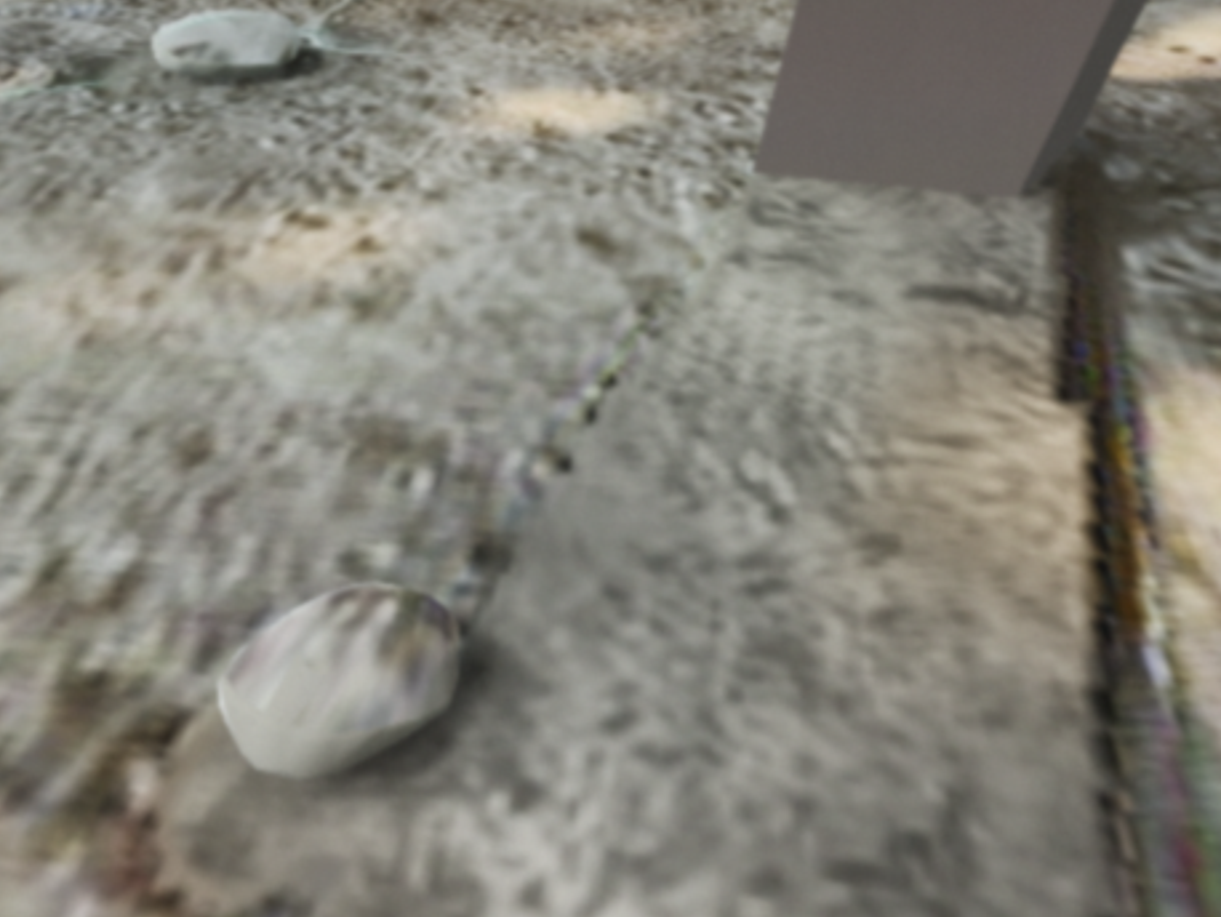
Q: The pale grey pebble at pixel <403, 654>: how wide?
A: About 2.1 centimeters
Q: Before I go further, how long is the pale grey pebble at pixel <403, 654>?
A: About 3.1 centimeters
Q: the brown post vs the pale grey pebble at pixel <403, 654>, which is further away
A: The brown post
